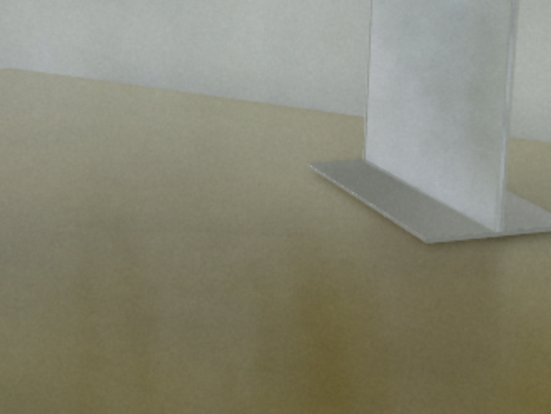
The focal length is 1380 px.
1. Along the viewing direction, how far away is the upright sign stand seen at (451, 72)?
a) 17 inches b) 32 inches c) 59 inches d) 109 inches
b
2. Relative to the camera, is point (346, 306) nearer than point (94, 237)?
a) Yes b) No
a
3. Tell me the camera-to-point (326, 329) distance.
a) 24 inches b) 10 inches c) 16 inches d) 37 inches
a
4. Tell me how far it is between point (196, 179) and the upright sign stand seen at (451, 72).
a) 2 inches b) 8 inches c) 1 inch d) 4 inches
b
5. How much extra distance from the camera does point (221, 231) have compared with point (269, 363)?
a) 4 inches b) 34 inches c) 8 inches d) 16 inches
c
